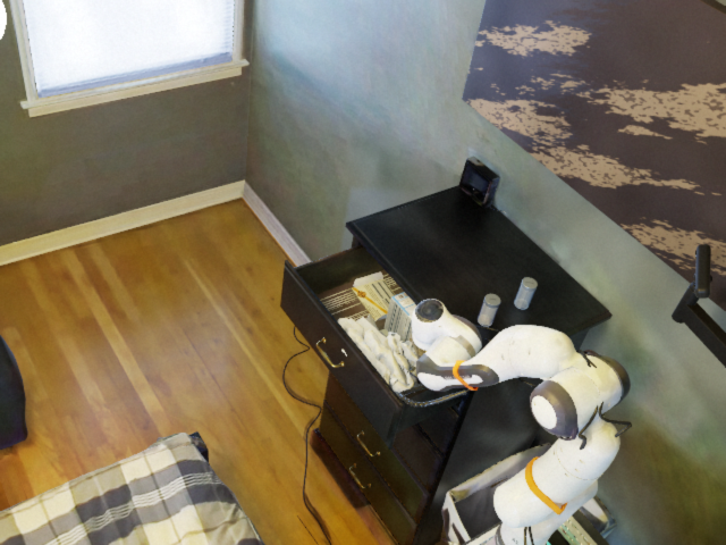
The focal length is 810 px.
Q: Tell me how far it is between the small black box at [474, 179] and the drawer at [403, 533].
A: 125 centimetres.
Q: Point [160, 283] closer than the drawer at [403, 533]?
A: No.
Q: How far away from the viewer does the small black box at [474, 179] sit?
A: 261 centimetres.
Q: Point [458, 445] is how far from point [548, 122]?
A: 98 centimetres.
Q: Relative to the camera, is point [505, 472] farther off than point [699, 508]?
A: Yes.
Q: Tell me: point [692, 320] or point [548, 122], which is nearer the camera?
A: Point [692, 320].
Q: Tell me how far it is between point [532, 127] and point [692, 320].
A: 75 centimetres.
